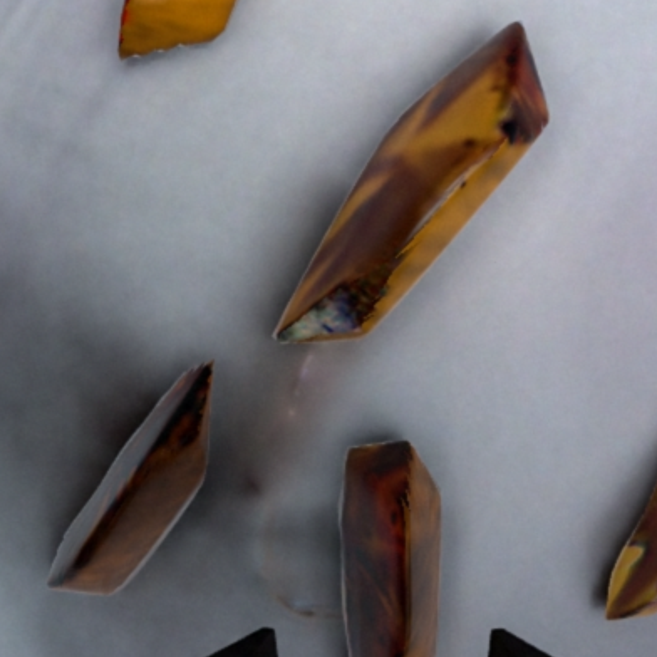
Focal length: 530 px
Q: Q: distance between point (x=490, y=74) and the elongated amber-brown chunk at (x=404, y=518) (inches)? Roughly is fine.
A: approximately 4 in
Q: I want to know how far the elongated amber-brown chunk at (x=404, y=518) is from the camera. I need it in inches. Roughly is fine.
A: approximately 4 in
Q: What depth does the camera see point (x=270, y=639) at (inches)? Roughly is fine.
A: approximately 4 in
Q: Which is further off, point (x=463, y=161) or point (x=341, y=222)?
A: point (x=341, y=222)
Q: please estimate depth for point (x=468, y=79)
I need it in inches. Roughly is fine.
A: approximately 4 in
